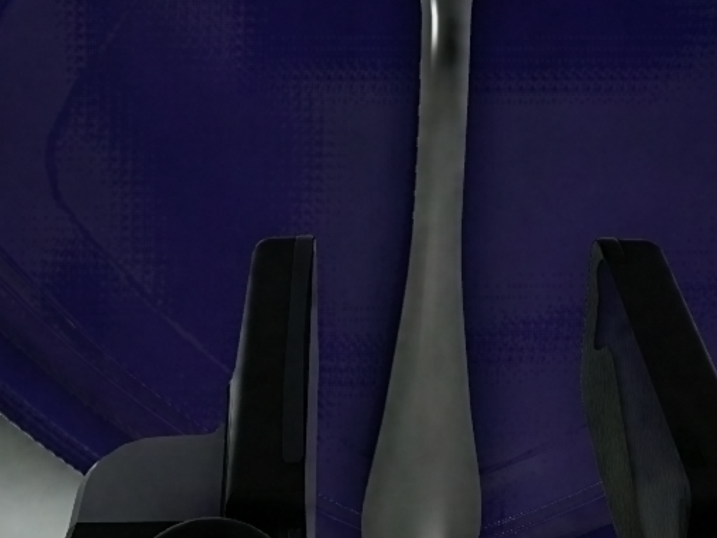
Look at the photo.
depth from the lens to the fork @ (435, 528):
20.1 cm.
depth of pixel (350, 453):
19.9 cm.
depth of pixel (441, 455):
18.9 cm.
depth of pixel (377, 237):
17.3 cm.
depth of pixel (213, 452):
9.5 cm.
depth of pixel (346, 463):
20.0 cm.
